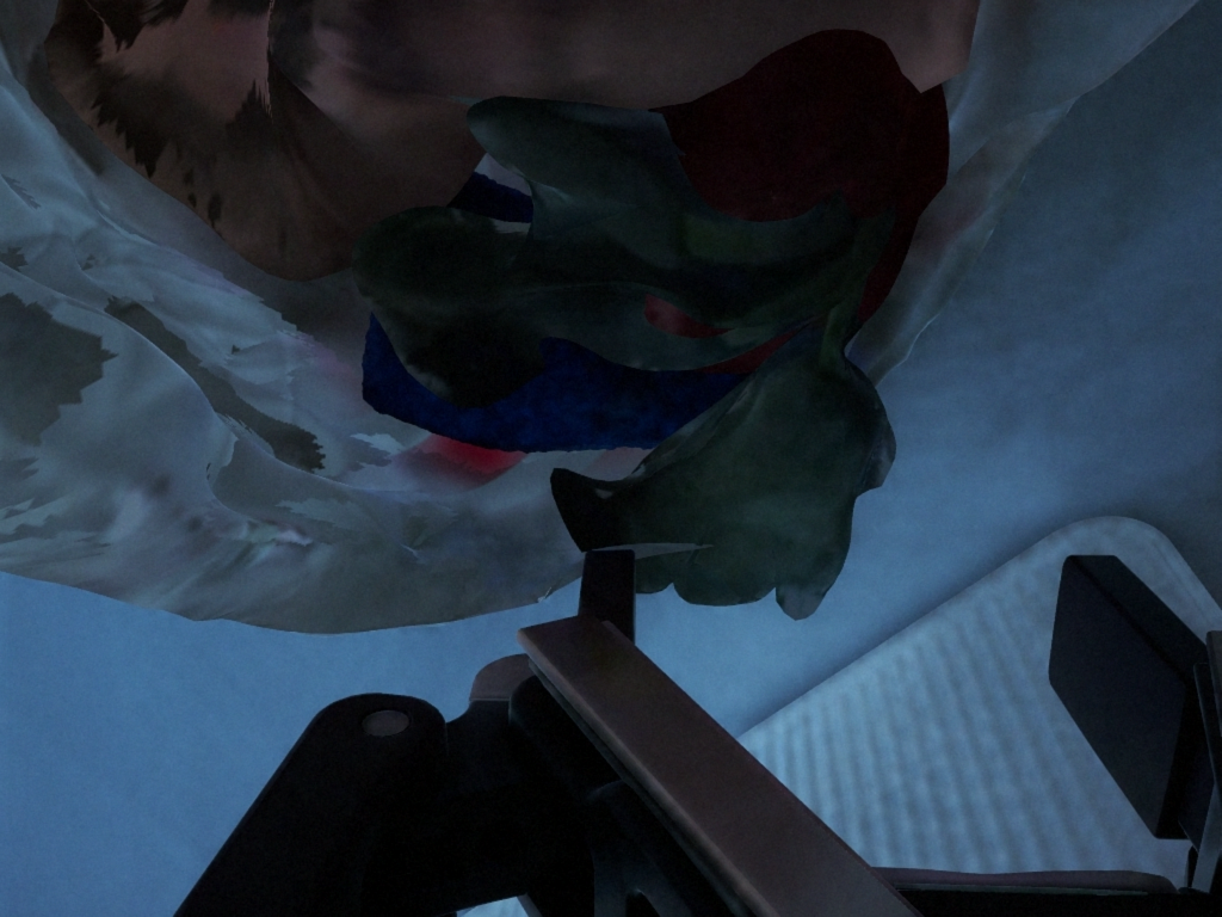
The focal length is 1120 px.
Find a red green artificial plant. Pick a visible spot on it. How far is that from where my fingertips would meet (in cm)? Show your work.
Where the fingertips would meet: pixel (838, 595), depth ~ 17.1 cm
Red green artificial plant: pixel (800, 258), depth ~ 20.8 cm
Ahead = object depth - fingertip depth = 20.8 - 17.1 = 3.7 cm
Right of the fingertips ~ 0.0 cm
Down from the fingertips ~ -5.8 cm
Distance = sqrt(ahead**2 + right**2 + down**2) = sqrt(3.7**2 + 0.0**2 + (-5.8)**2) = 6.9 cm
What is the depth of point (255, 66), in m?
0.198
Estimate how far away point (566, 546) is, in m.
0.239
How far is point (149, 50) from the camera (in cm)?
23.9
